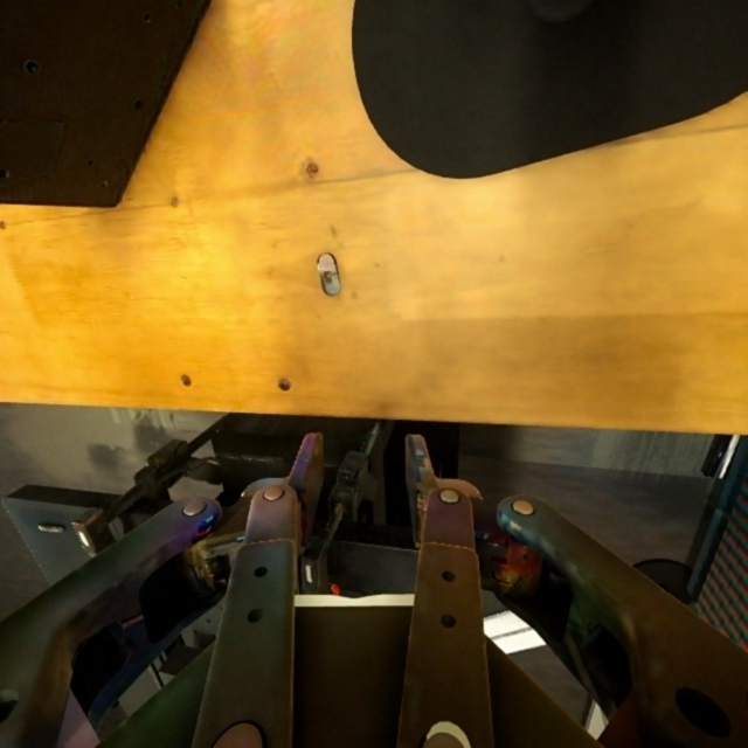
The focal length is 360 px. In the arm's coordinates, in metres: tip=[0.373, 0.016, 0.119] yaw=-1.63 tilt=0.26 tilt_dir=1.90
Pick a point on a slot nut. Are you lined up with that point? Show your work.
Slot nut: at (330, 261)
Spot straight below the gripper: (402, 373)
Gap right in the picture ≈ -0.043 m
Gap up in the picture ≈ 0.067 m
Picture right, in the arm's axes = (cos(yaw), sin(yaw)) = (cos(-1.63), sin(-1.63)) = (-0.059, -0.998)
Picture up, in the arm's axes = (-sin(yaw), cos(yaw)) = (0.998, -0.059)
Move = gap right · picture right + gap up · picture up = -0.043 · (-0.059, -0.998) + 0.067 · (0.998, -0.059) = (0.069, 0.039) m
New position = tip + move = (0.373, 0.016) + (0.069, 0.039) = (0.442, 0.055) m
Length of the move = √(0.069² + 0.039²) = 0.079 m
Lined up (within 0.02 m)? 0.079 ≥ 0.02, so no
